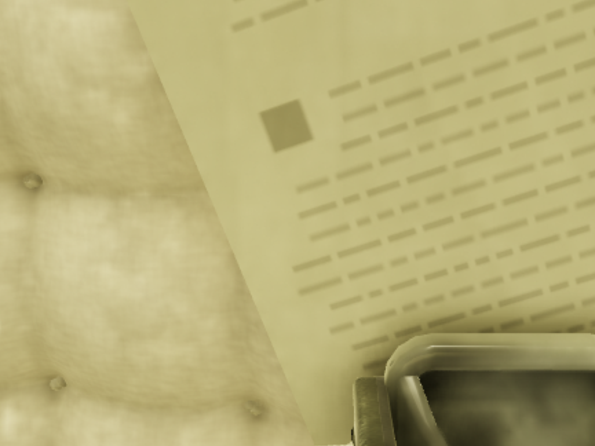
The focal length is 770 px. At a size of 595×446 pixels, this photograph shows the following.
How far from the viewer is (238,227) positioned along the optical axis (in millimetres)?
161

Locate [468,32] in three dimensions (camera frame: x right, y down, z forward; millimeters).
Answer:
(32, -35, 145)

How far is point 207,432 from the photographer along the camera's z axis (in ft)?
0.772

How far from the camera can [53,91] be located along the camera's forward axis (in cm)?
20.0

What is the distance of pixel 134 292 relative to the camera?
0.705ft

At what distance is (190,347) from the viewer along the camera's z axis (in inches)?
8.62

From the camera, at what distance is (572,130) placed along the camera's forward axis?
14.8 cm

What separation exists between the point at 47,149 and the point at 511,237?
4.98 inches

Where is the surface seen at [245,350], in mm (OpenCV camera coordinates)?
(-14, 37, 221)

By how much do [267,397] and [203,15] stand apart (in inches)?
4.76

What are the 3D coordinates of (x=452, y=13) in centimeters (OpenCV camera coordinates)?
(2.9, -3.9, 14.4)

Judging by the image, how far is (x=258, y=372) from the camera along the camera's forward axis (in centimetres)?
22.3

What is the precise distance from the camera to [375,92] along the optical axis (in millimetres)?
150

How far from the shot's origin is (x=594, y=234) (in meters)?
0.153
